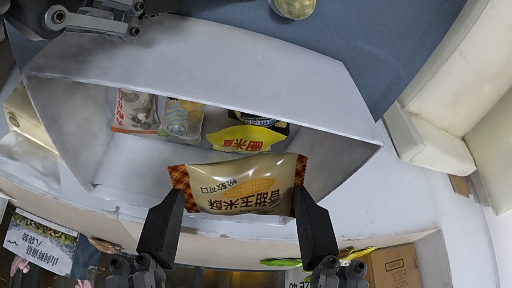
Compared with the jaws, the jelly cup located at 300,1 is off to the right.
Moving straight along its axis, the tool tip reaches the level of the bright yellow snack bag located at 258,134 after 11.9 cm.
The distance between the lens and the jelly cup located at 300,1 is 15.1 cm.
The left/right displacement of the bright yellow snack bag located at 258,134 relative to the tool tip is 1.9 cm to the right.
